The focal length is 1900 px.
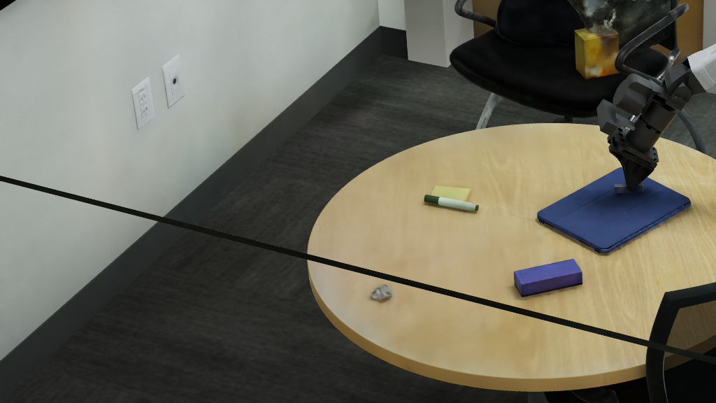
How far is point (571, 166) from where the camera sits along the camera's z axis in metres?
3.996

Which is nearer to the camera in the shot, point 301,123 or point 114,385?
point 114,385

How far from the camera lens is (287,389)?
4.599 m

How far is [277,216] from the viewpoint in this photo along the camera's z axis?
5.266 m

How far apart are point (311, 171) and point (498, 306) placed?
2.419 meters

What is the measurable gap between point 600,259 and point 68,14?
157.1 centimetres

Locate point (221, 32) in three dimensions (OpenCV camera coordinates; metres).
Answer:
(-0.374, -0.462, 5.186)

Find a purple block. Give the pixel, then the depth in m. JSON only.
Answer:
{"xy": [570, 276], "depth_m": 3.603}

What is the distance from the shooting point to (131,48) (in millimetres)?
4830

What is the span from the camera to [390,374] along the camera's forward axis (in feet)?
15.144

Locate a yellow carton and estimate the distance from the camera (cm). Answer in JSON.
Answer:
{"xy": [591, 46], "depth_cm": 477.5}

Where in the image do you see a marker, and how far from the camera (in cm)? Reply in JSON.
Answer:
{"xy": [433, 198], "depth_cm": 390.4}

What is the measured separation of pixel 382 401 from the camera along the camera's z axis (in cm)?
453.0

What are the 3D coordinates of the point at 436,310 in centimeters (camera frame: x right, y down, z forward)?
(14.9, 20.6, 358.8)

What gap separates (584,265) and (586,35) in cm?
124.5

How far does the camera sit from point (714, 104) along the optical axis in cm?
560.1

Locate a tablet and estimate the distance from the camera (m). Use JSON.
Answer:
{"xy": [599, 210], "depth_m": 3.810}

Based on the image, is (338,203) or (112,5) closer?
(338,203)

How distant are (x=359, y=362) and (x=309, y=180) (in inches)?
34.83

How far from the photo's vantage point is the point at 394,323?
11.688 ft

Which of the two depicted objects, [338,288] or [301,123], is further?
[301,123]
